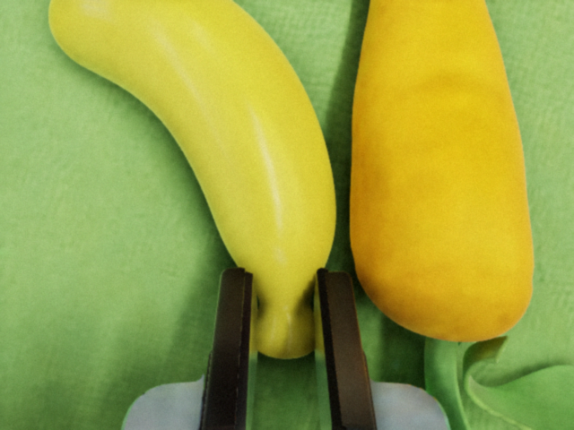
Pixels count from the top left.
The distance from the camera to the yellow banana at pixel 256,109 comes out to 90 mm.
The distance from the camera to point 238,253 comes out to 98 mm.
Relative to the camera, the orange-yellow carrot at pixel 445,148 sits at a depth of 87 mm.
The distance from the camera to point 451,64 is 96 mm.
